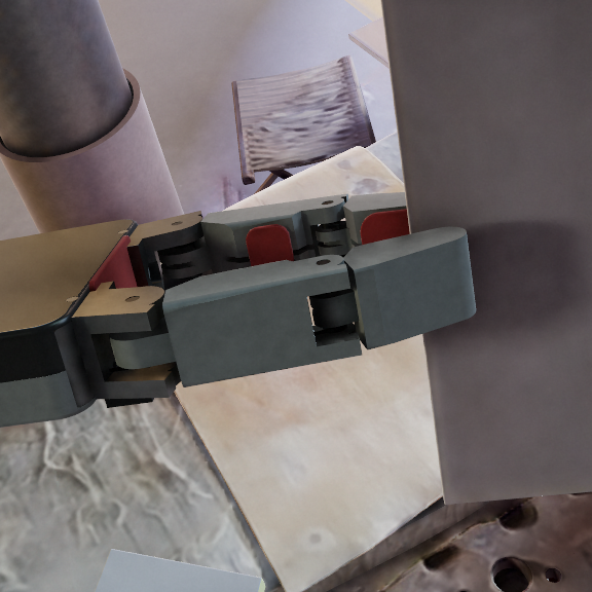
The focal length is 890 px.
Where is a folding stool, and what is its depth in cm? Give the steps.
Pixel: (282, 121)
Edge pixels: (237, 139), (365, 103)
Span in the image = √((365 − 237)² + (139 − 103)²) = 133 px
True span ≈ 25.8 cm
Depth = focal length × true span / span in the image = 890 × 25.8 / 133 = 172.6 cm
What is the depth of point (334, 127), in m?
1.699
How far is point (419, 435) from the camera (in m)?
0.631
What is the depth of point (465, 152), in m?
0.365
